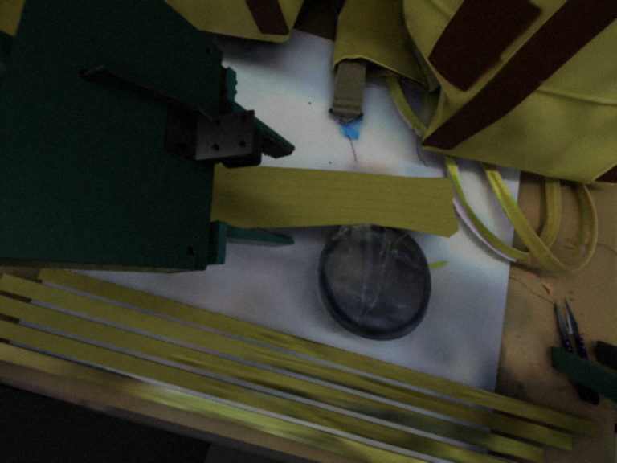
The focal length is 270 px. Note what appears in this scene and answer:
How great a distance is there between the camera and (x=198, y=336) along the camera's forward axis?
0.262 m

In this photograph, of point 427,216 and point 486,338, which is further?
point 486,338

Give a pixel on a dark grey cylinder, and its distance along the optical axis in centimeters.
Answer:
(353,278), 23.0 centimeters

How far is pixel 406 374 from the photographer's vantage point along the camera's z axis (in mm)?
275

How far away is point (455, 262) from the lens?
0.312 metres

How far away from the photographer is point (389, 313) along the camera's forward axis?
8.92 inches

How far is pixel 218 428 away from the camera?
0.839ft

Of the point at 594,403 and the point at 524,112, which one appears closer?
the point at 524,112

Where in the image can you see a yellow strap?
[458, 452]

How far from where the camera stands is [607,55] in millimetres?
190

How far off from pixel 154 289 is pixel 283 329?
13.8 cm

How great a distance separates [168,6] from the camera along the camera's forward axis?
0.153 m

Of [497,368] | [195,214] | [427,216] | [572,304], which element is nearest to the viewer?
[195,214]

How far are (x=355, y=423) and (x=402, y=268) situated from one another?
0.160 meters

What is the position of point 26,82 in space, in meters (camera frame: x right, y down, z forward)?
(-0.106, -0.056, 0.100)

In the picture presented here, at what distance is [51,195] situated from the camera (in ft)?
0.334

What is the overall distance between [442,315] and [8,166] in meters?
0.345

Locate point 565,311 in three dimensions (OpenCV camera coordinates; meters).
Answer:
(0.307, 0.095, 0.318)

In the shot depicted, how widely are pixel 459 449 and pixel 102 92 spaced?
39.8 centimetres

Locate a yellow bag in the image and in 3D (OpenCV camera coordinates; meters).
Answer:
(546, 67), at (0.168, -0.116, 0.188)
